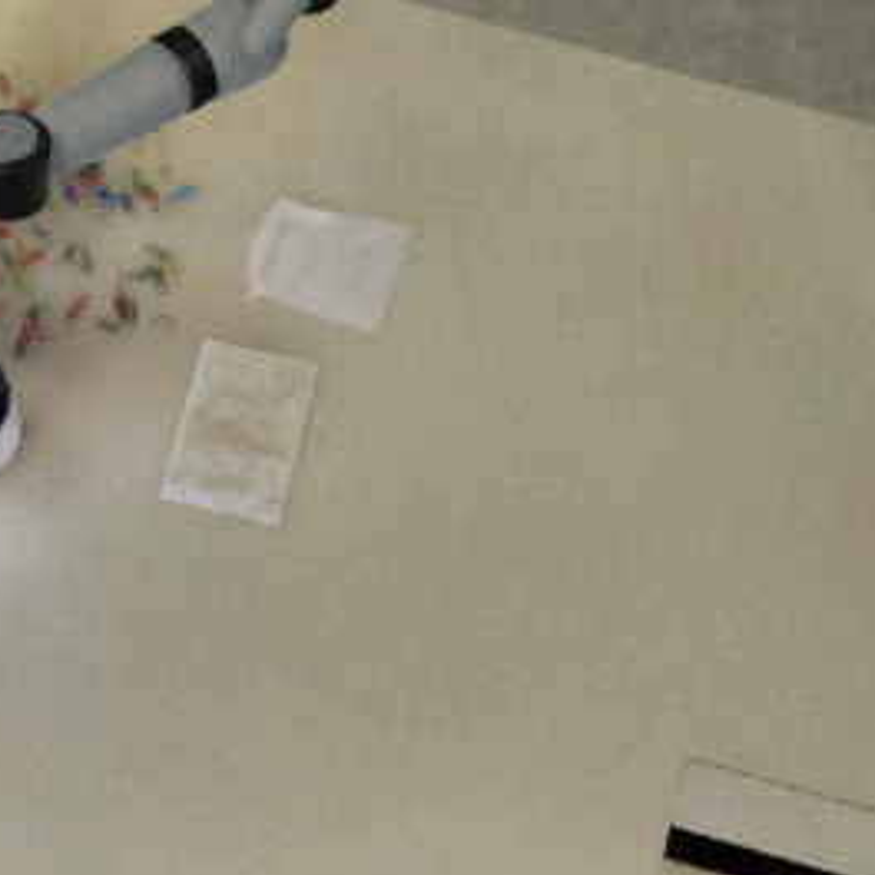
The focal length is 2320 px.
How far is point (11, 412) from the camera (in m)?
1.876
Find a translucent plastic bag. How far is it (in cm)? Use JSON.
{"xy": [349, 260], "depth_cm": 194.8}
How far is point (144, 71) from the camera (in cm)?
172.4
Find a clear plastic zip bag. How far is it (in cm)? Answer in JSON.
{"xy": [240, 472], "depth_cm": 193.1}
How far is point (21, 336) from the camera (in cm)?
196.3
